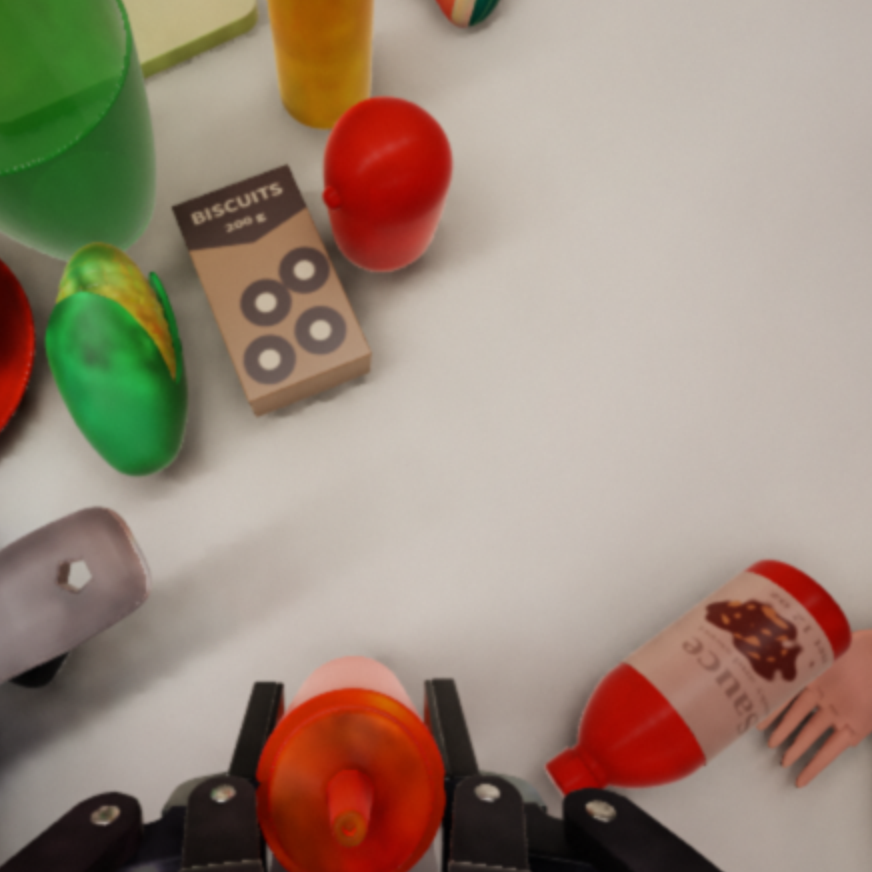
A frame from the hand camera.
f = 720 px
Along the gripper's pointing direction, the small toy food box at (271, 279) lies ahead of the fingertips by 3 inches.
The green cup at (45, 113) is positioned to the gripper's left.
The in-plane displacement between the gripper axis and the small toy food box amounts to 1 inch left and 4 inches up.
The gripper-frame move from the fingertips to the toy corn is 2 inches left, 3 inches up and 2 inches forward.
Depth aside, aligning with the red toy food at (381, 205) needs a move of 0 inches right and 5 inches up.
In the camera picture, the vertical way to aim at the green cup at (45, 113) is up.
